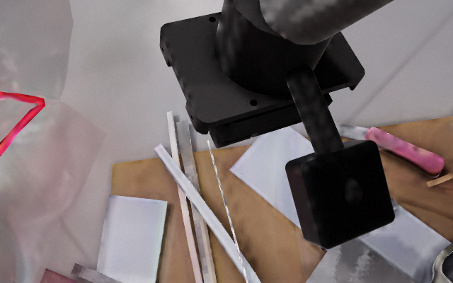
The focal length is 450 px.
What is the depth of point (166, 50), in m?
0.240
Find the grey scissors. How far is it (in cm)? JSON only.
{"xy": [437, 272], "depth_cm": 34.9}
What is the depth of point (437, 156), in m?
0.385
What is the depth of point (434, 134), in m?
0.399
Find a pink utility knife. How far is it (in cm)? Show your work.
Pixel: (381, 137)
Opposite edges: (338, 123), (442, 169)
Span in the image = sqrt((442 - 338)^2 + (169 - 123)^2) = 114 px
Actual span ≈ 9.6 cm
Distance = focal length * actual span / span in the image = 450 * 9.6 / 114 = 37.9 cm
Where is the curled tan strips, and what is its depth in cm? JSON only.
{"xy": [431, 182], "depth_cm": 38.5}
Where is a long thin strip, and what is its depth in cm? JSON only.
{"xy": [185, 220], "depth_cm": 42.8}
